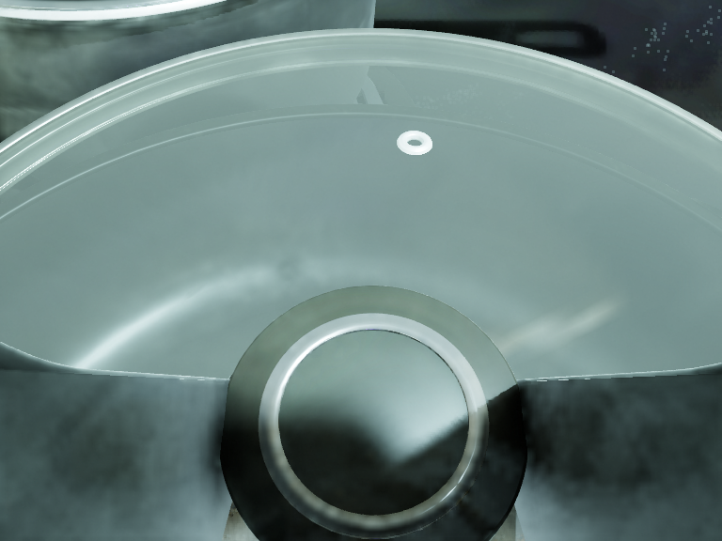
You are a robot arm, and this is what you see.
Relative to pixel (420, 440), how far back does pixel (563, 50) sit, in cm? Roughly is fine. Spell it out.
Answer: Twenty-six centimetres
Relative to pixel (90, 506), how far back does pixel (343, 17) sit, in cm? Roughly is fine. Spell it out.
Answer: Nineteen centimetres
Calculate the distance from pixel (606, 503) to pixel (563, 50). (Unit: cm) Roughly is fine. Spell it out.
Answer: Thirty-three centimetres
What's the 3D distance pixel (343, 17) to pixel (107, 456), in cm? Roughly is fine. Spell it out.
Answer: Twenty-two centimetres
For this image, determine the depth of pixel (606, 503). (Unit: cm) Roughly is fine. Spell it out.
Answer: Seven centimetres
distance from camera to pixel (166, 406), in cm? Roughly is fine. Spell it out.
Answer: Eight centimetres
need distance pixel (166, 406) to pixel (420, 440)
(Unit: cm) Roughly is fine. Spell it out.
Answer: Four centimetres
